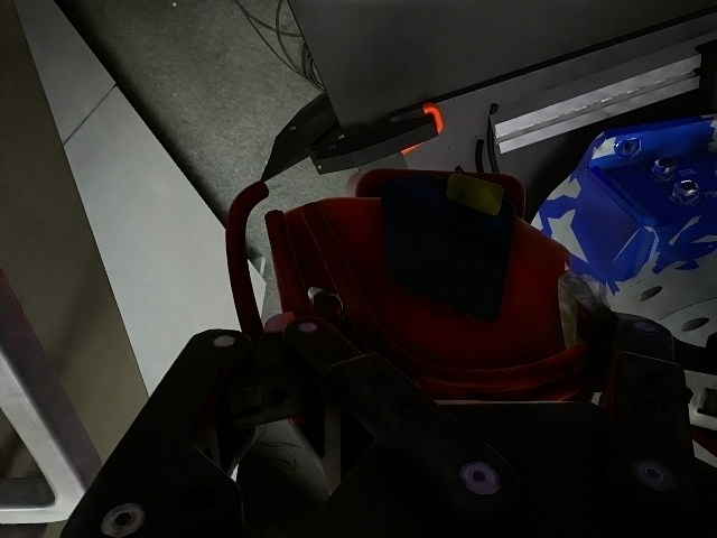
Is pixel (555, 466) more remote from the camera than pixel (195, 228)? Write 1 for yes and 0 for no.
=> 0
Which of these is closer to the viewer: pixel (463, 457) or pixel (466, 209)?
=> Pixel (463, 457)
Let me know the depth of pixel (513, 201). Give it in centimeters. A rough figure will do. Spell it out.
=> Sixteen centimetres
Which has the larger distance to the camera, pixel (528, 484) or pixel (489, 293)?
=> Pixel (489, 293)
how far is pixel (489, 293) from pixel (513, 201) in real life
Give it in centimeters. A rough figure will do. Spell it out.
=> Four centimetres
